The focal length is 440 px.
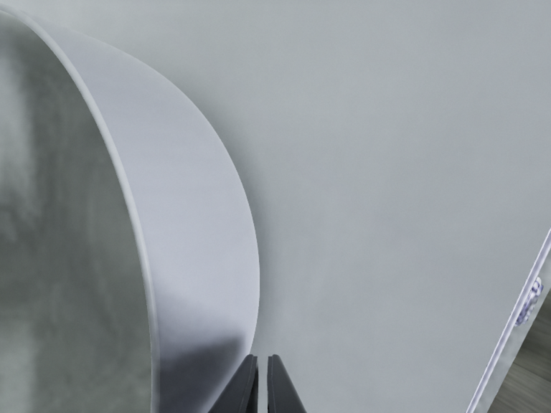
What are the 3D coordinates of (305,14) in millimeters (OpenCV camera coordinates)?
(10, -60, 138)

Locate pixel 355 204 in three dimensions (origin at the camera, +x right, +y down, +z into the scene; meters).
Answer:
(0.025, -0.001, 0.136)

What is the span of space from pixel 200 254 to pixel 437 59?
0.080m

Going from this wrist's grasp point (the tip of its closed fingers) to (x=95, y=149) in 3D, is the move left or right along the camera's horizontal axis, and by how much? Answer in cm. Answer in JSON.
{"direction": "left", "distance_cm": 8.1}

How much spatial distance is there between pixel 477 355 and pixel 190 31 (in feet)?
0.484

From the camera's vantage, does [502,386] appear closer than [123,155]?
No

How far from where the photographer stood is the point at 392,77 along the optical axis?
0.124 metres

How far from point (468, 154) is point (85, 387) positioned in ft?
0.628

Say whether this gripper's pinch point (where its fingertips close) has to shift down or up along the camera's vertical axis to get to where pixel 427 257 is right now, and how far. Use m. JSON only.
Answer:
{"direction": "up", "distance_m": 0.028}

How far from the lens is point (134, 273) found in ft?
0.665

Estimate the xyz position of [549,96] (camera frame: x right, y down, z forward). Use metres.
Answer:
(0.064, -0.026, 0.103)

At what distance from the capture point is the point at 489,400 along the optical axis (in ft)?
1.054

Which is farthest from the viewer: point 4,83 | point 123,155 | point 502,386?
point 502,386

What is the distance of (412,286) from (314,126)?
0.058 m

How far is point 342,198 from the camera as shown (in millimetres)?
138

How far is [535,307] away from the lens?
0.970 feet

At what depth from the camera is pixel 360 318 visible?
0.459 ft

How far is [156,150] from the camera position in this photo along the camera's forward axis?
105 mm

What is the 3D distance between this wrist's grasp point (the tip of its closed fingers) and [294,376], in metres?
0.047

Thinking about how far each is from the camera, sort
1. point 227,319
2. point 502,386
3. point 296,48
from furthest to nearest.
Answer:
point 502,386
point 296,48
point 227,319

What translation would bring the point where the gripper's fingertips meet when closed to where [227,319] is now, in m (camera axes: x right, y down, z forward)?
(-0.009, -0.013, -0.001)

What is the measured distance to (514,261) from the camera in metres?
0.112

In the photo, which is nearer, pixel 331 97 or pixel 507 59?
pixel 507 59

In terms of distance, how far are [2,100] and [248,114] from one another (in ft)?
0.360

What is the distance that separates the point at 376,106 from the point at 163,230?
7.1cm

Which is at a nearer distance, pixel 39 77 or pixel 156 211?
pixel 156 211

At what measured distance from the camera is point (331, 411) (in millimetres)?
152
